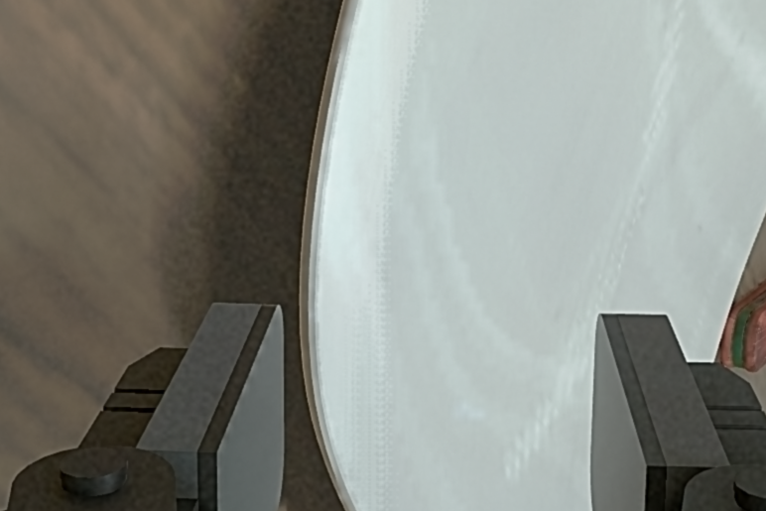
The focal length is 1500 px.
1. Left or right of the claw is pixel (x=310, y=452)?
Left
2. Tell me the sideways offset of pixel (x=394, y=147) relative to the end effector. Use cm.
Left: 0.9cm
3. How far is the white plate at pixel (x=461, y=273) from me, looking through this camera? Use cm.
27.5cm
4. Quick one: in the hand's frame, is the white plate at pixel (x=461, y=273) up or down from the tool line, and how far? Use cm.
Down: 2.7cm
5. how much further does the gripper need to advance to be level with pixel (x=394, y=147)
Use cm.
9.4cm
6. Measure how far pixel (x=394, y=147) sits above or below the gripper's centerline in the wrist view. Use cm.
Up: 0.4cm
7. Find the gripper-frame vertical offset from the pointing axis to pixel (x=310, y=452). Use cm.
Down: 4.7cm
